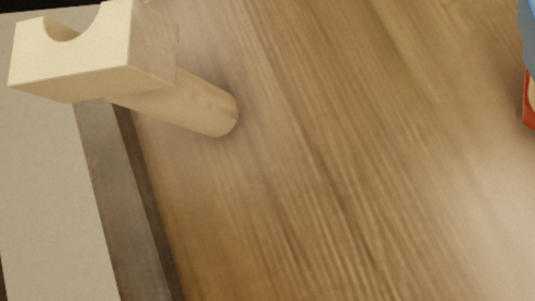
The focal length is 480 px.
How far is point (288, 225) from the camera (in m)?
0.271
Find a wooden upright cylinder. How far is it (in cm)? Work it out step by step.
Location: (197, 106)
Edge pixels: (165, 121), (182, 69)
Size in pixels = √((182 − 165)² + (121 − 69)²) = 55 px
True size ≈ 2.9 cm
Distance = focal length × true size / size in pixels = 480 × 2.9 / 55 = 25.3 cm
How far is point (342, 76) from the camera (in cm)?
28.0
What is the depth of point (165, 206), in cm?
30.2
